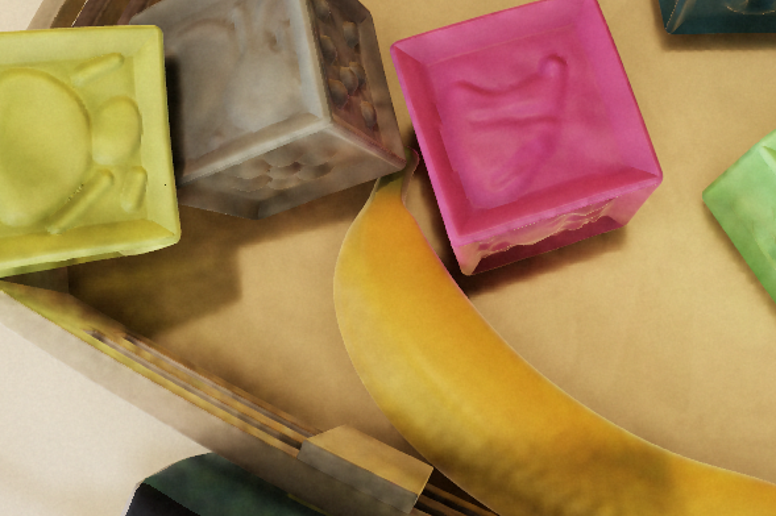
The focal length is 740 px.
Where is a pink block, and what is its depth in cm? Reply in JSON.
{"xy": [528, 145], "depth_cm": 16.9}
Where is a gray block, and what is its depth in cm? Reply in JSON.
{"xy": [247, 38], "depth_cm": 16.5}
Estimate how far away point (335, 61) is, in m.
0.18
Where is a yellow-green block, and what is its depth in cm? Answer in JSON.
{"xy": [46, 179], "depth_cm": 13.8}
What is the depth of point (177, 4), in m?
0.17
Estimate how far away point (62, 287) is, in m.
0.22
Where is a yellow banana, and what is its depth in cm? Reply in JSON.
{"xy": [385, 298], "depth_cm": 18.6}
